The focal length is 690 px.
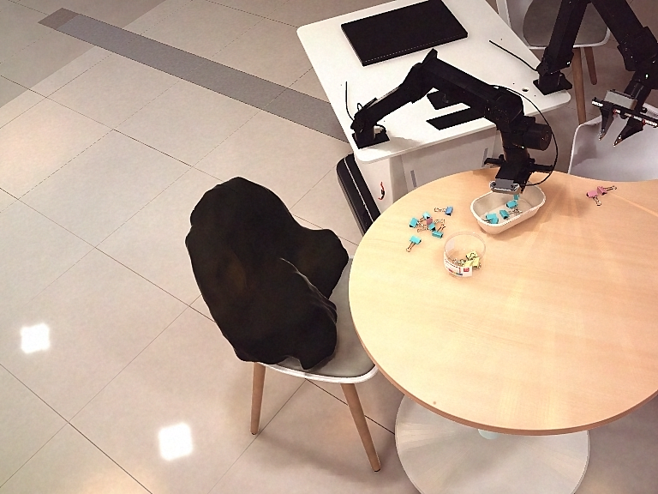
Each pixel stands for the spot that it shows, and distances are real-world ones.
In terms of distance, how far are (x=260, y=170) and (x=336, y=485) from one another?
1.591m

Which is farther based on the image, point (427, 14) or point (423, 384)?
point (427, 14)

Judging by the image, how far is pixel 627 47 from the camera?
1703mm

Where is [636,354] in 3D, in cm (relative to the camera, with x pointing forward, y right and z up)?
(148.2, 65.7, -23.0)

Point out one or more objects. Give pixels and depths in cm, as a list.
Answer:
- black rectangular slab (408, 35): 239.5 cm
- clear container (460, 268): 165.4 cm

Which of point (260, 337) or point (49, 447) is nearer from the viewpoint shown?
point (260, 337)

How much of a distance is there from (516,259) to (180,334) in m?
1.443

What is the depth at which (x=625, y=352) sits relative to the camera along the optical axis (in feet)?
4.882

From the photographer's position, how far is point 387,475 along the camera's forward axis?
7.133 feet

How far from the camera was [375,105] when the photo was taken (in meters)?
1.907

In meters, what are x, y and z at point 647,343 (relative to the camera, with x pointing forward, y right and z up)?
(1.496, 0.687, -0.208)

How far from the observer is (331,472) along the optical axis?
220.5cm

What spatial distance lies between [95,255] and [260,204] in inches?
53.21

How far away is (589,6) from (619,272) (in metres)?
1.736

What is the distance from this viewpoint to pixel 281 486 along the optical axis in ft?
7.209

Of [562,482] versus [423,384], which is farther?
[562,482]

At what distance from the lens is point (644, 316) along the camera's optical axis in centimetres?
154.4

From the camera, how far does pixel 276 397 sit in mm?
2419
